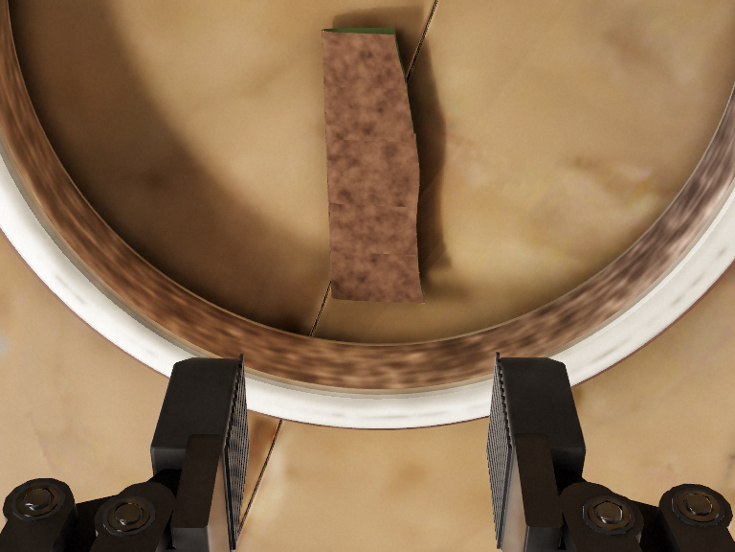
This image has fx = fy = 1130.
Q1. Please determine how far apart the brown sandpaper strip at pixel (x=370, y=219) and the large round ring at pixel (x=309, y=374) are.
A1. 3.5 cm

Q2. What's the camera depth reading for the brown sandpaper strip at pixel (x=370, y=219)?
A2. 23.4 cm

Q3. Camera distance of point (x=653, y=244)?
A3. 23.1 cm

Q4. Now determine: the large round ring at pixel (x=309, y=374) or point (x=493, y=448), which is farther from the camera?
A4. the large round ring at pixel (x=309, y=374)

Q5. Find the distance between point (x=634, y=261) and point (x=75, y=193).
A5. 11.7 cm

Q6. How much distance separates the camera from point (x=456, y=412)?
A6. 23.3 cm

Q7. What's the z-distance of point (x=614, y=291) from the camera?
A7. 23.1 cm

